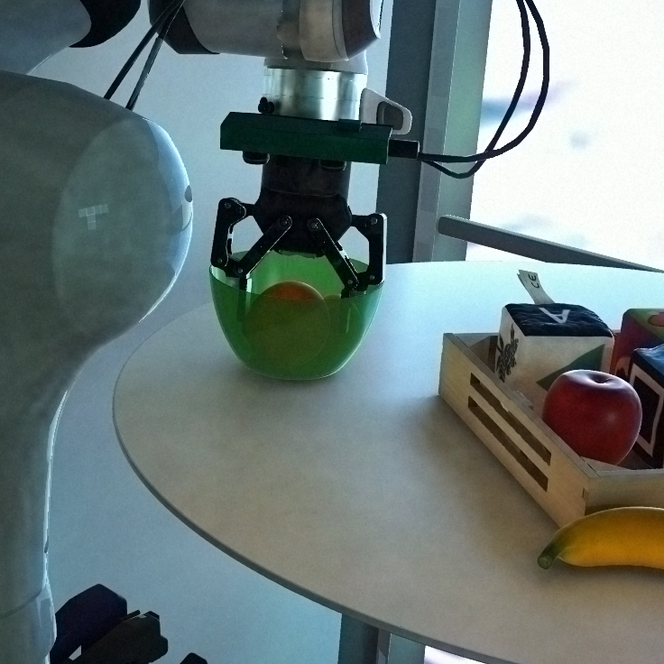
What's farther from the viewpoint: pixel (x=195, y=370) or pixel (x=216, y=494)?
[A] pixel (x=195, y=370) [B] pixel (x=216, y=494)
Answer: [A] pixel (x=195, y=370)
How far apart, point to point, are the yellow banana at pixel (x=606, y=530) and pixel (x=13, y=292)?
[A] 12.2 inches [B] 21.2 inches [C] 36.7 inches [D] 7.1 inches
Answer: [B] 21.2 inches
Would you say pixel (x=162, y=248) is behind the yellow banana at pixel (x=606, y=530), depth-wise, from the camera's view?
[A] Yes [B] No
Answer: [B] No
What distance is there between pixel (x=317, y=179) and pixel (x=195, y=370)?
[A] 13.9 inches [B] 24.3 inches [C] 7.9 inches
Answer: [C] 7.9 inches
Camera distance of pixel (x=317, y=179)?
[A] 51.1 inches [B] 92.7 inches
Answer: [A] 51.1 inches
